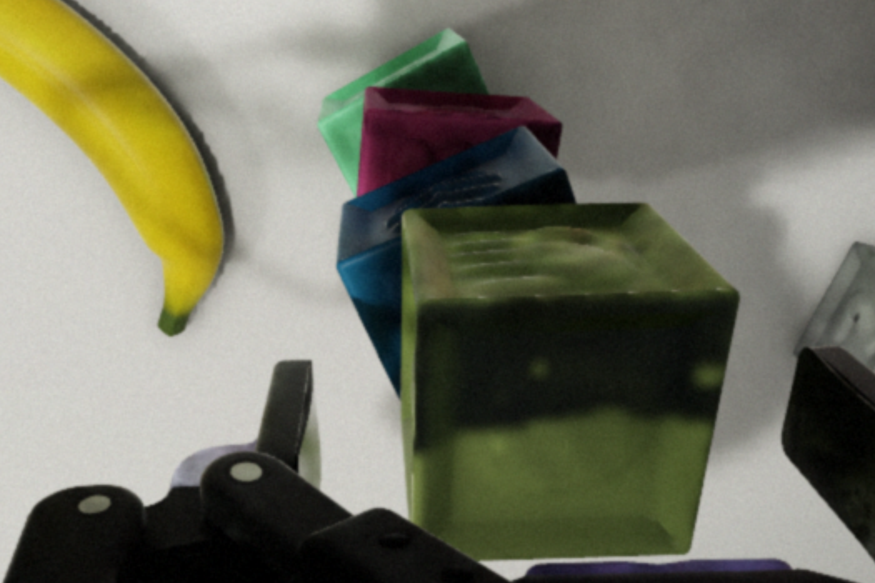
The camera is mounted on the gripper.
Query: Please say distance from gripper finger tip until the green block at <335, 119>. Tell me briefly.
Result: Around 15.0 cm to the green block at <335, 119>.
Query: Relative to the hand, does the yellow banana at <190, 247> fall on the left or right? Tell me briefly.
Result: Easy: left.
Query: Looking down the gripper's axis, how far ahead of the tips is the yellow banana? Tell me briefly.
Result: 16.5 cm along the approach axis.
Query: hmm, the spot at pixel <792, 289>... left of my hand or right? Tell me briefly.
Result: Right, as far as I can tell.
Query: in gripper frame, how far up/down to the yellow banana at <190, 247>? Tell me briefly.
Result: Move the gripper 2.7 cm down.
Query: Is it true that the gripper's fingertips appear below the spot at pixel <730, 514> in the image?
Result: No.
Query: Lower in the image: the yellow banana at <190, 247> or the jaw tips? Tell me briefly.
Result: The jaw tips are lower in the image.
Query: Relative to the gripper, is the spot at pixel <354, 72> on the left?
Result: yes
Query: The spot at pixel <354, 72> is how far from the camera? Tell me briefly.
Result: It's 32.9 cm away.
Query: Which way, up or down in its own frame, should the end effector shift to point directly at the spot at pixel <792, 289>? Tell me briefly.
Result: It's down in the gripper's frame.
